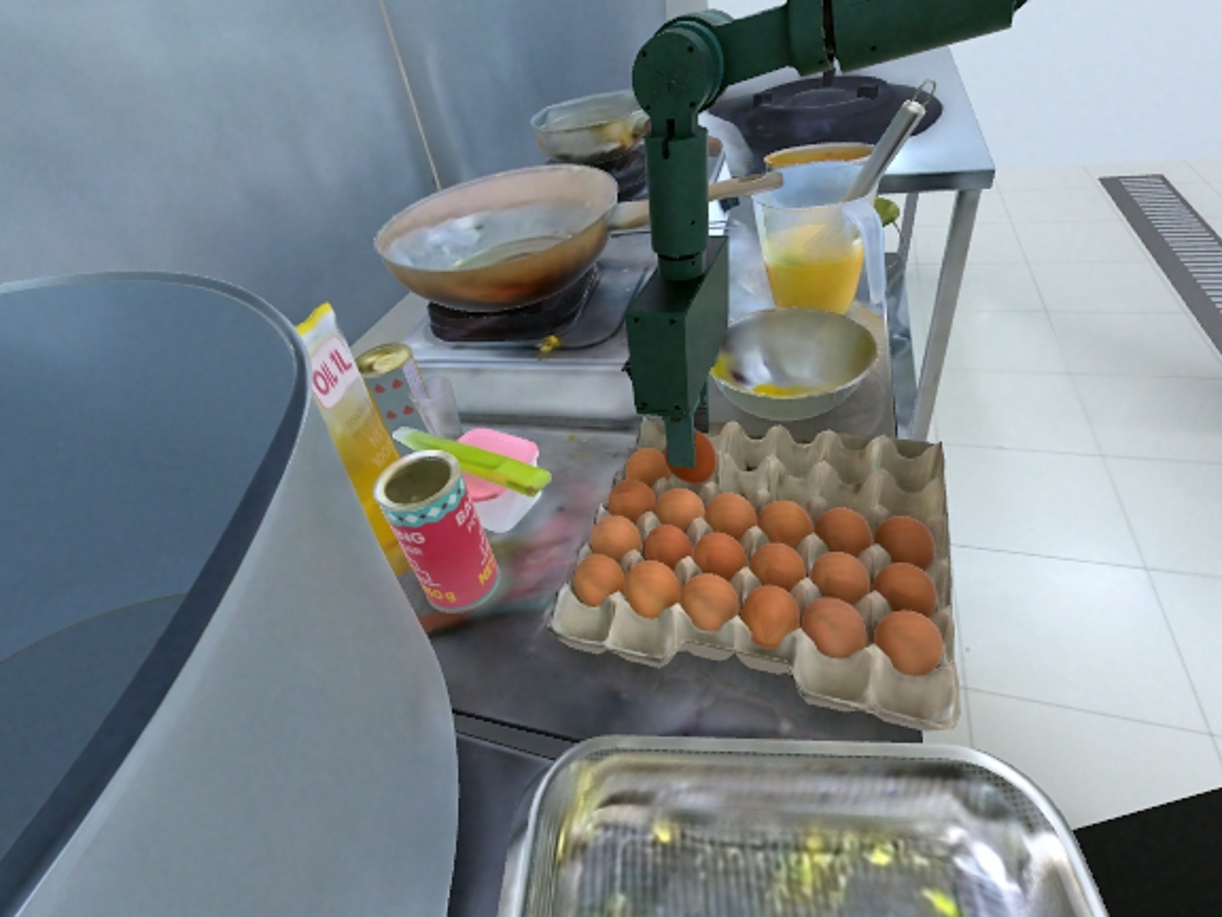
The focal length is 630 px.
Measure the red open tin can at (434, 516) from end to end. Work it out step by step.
Real size ≈ 15.4 cm
Opposite edges: (404, 456), (478, 604)
Size in pixels = sqrt((478 - 404)^2 + (604 - 456)^2) = 165 px
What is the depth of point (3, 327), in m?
0.368
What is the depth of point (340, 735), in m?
0.202
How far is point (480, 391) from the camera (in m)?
0.784
